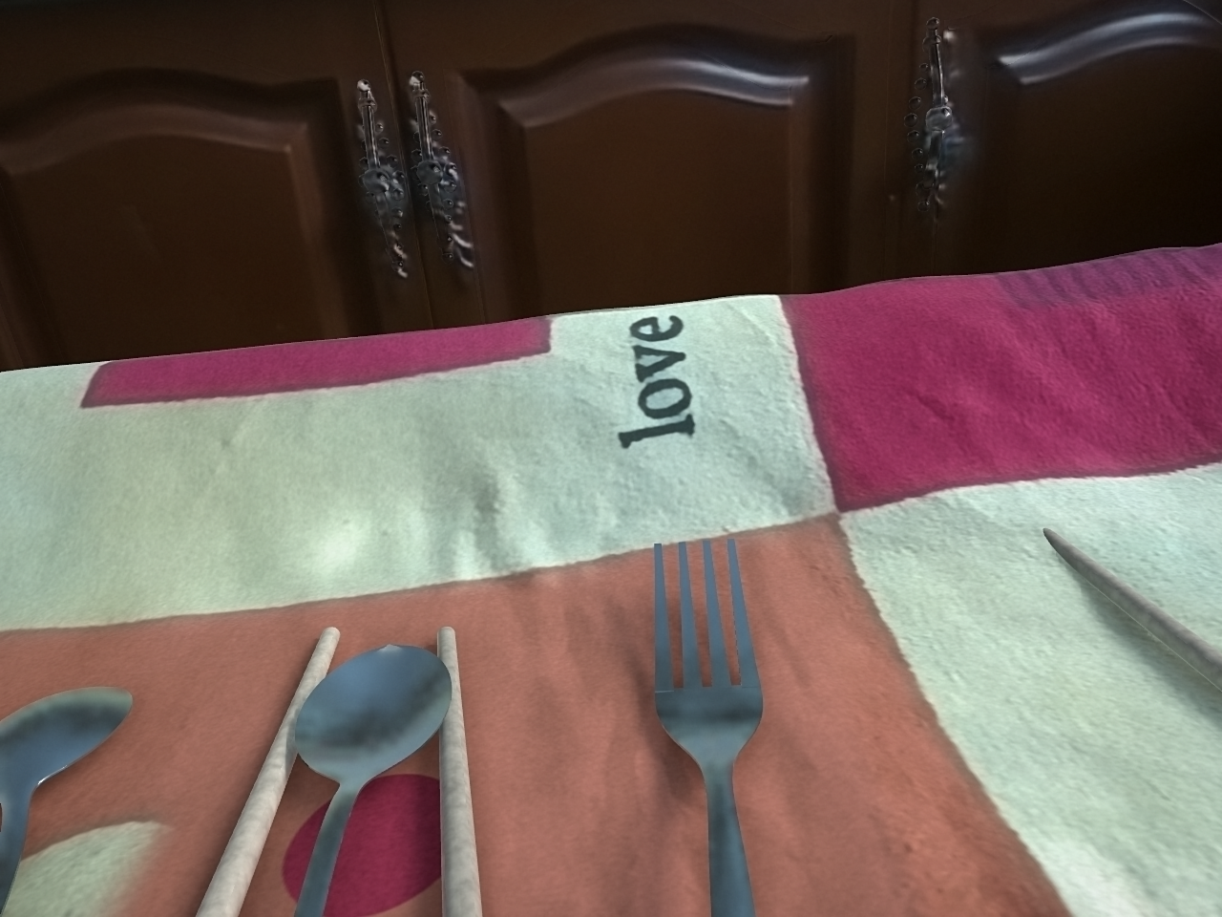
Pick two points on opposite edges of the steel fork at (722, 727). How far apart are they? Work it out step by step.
Real size: about 2.0 cm
Edges: (663, 728), (757, 727)
Size in the image = sqrt((757 - 663)^2 + (728 - 727)^2) = 94 px
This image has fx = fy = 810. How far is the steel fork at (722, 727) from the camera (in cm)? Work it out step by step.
Distance from the camera = focal length * real size / size in the image = 810 * 2.0 / 94 = 17.2 cm
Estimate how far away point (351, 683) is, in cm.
19.3
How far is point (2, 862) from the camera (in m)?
0.157
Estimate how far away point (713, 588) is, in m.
0.208
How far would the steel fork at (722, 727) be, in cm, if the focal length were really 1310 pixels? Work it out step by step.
Distance from the camera = focal length * real size / size in the image = 1310 * 2.0 / 94 = 27.9 cm
